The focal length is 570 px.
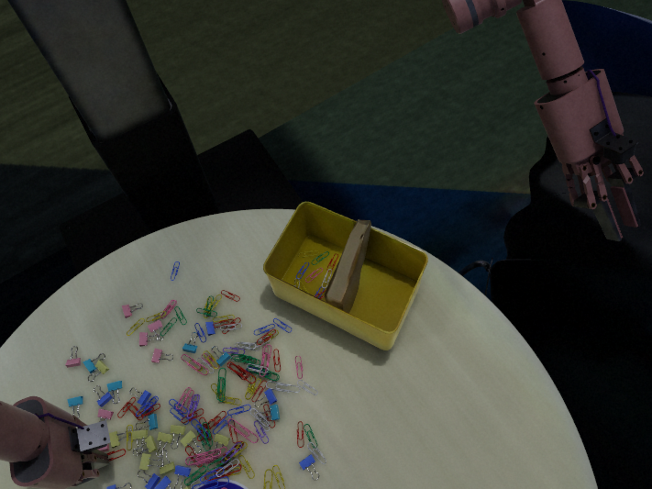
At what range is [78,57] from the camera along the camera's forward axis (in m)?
0.704

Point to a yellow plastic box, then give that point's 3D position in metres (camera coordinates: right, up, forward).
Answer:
(403, 261), at (0.114, -0.023, 0.851)

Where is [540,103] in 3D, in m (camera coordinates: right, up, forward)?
(0.249, 0.165, 0.656)

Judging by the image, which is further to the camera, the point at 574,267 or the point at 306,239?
the point at 574,267

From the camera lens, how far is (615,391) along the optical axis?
1083 millimetres

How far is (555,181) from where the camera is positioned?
103.6cm

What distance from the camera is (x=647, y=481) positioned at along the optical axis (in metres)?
1.011

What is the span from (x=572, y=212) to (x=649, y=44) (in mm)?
328

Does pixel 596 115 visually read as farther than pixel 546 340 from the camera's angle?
No

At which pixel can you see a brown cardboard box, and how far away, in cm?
(338, 292), 76.1 cm

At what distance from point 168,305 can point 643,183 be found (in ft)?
2.767

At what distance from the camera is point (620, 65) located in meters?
0.975

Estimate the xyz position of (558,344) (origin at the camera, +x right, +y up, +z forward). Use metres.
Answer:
(0.452, -0.192, 1.131)

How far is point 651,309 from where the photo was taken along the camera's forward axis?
3.777 feet

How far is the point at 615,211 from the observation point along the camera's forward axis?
1078mm

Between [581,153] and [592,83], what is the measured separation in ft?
0.263

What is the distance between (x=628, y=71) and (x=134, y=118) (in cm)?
83.4

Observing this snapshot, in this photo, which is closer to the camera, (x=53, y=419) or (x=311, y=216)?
(x=53, y=419)

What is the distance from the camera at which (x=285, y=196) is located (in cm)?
145.7
